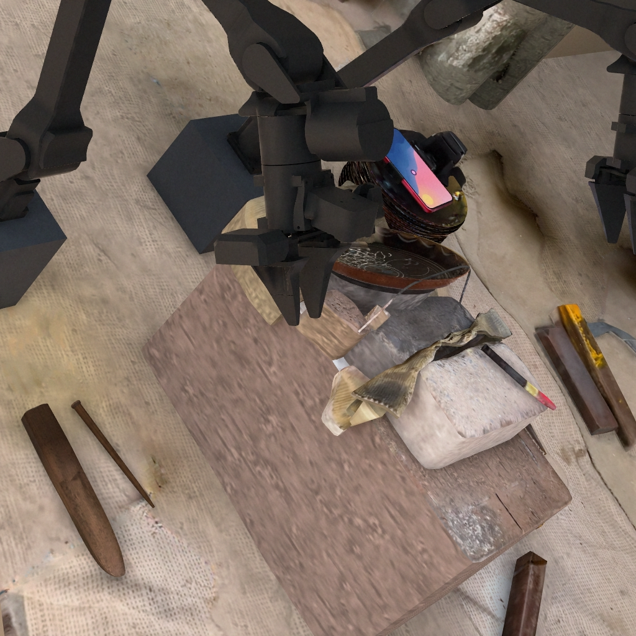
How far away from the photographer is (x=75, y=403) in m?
1.758

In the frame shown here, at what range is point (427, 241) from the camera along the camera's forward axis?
1.829 m

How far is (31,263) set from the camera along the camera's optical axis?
172.2cm

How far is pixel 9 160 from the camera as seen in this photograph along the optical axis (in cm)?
158.8

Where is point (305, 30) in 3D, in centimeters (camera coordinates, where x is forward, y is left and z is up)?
(139.2, 1.2, 27.1)

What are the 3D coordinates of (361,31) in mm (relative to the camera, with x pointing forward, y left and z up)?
(2631, -77, 509)

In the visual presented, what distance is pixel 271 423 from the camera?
175.7cm

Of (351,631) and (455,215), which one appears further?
(455,215)

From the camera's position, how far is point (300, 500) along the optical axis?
1744mm

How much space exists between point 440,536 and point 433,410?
0.458 feet

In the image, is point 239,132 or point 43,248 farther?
point 239,132

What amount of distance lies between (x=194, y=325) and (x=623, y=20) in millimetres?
620

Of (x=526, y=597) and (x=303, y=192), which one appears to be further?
(x=526, y=597)

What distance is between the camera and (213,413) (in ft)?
5.959

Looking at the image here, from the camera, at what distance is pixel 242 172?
1.998m

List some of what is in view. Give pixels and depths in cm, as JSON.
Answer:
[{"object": "brown metal punch", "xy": [109, 449], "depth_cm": 175.1}, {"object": "dark reddish-brown bar", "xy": [530, 582], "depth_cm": 203.7}, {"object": "flat brown wooden stick", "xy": [79, 487], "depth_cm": 167.5}, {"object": "twisted cloth strip", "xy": [392, 399], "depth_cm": 160.4}, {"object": "mobile phone", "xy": [423, 179], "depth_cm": 229.0}, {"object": "dark reddish-brown block", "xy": [549, 337], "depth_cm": 249.1}]

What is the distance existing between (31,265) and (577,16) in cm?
69.6

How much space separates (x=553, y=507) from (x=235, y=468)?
38.7 cm
